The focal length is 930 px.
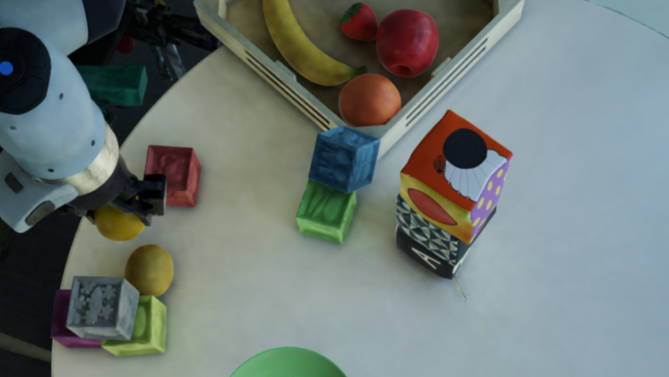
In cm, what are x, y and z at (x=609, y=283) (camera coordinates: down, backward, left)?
(10.8, -105.7, -31.2)

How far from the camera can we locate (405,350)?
41.02 inches

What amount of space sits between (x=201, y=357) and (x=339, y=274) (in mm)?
182

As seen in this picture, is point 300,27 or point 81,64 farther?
point 81,64

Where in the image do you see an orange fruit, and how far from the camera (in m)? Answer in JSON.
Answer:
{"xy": [366, 95], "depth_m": 1.074}

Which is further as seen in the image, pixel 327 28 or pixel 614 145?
pixel 327 28

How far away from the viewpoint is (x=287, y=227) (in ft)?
3.613

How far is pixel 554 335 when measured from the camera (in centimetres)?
103.9

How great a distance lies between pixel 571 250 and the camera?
3.523ft

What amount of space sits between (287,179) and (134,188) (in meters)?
0.225

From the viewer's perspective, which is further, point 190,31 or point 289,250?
point 190,31

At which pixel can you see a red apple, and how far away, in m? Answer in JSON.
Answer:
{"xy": [396, 46], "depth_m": 1.098}

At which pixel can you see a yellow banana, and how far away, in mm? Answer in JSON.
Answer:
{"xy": [328, 74], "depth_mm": 1132}

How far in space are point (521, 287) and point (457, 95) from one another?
252mm

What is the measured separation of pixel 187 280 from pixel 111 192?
200 millimetres

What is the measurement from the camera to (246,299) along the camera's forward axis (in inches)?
42.21

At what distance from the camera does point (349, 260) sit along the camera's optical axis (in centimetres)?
108.3

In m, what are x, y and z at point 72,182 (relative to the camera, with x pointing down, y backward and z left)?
(-0.006, -0.845, 0.237)

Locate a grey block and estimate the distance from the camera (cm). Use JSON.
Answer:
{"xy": [97, 298], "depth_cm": 96.8}

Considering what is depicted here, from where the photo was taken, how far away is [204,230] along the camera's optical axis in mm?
1105

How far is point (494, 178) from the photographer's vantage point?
34.03 inches

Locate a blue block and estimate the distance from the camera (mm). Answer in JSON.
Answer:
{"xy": [336, 164], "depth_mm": 1037}
